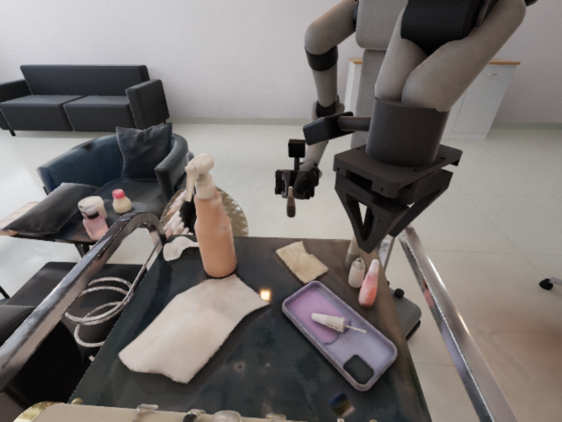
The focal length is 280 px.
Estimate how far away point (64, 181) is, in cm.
138.0
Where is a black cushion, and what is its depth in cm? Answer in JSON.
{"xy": [147, 155], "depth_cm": 158.2}
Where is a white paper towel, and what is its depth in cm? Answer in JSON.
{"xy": [211, 325], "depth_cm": 37.2}
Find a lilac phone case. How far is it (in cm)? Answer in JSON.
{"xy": [340, 352], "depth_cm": 35.7}
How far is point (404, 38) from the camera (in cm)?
21.0
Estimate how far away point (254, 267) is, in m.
0.485
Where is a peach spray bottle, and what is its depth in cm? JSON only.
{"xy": [208, 210], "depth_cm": 39.7}
